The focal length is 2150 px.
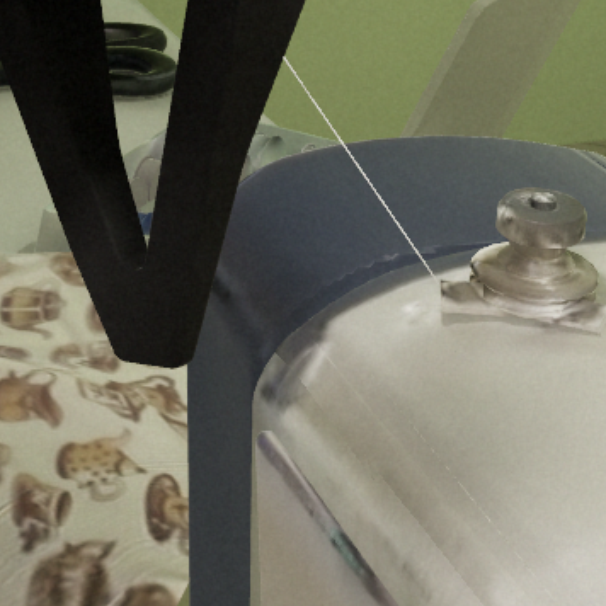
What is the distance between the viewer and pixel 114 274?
0.32 meters

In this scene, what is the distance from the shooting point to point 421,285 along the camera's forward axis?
0.41 metres

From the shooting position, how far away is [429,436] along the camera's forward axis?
1.219 ft

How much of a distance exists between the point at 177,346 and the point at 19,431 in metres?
0.34

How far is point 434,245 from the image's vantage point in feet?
1.38

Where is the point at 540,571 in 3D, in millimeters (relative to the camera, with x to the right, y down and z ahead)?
(37, 42, 336)

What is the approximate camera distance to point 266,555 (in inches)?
16.32

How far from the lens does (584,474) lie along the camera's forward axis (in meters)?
0.35

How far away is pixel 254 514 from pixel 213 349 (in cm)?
4.1

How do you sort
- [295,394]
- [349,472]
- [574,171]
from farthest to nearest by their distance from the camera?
[574,171] > [295,394] > [349,472]

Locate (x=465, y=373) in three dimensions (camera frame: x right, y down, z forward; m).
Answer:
(0.029, 0.013, 0.381)

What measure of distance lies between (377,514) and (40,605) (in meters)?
0.26

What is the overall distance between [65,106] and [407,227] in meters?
0.12

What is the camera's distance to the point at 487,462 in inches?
14.18

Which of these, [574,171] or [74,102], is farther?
[574,171]

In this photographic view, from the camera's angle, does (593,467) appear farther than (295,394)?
No

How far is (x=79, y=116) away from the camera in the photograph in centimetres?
32.2

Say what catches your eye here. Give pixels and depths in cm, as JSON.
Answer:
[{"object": "sewing machine winder tension", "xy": [554, 276], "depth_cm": 39.1}]
